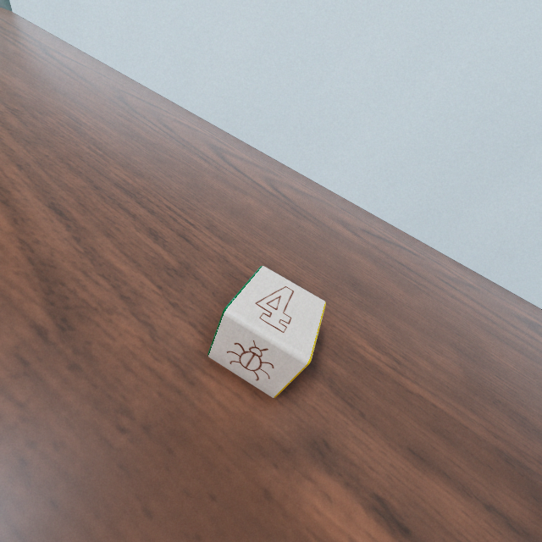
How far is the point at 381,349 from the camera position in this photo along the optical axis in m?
0.12

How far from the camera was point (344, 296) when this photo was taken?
5.71 inches

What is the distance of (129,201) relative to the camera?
13.7 cm

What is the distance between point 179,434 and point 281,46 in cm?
43.3

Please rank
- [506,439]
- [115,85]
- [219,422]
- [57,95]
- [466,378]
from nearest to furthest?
[219,422], [506,439], [466,378], [57,95], [115,85]

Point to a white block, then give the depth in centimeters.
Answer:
(273, 325), 6.7 centimeters

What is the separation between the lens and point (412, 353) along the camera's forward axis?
0.13 m

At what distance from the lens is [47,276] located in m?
0.08

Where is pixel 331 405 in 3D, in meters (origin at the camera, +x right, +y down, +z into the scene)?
(0.025, 0.054, 0.087)

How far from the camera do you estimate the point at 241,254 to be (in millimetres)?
139

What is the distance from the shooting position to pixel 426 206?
29.6 cm

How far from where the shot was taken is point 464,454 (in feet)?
0.30

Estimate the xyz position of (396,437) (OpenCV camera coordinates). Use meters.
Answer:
(0.051, 0.067, 0.086)

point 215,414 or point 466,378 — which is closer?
point 215,414

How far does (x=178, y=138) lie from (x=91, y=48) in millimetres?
448

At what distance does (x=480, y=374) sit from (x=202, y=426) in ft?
0.56

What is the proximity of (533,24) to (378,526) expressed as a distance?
1.309 ft
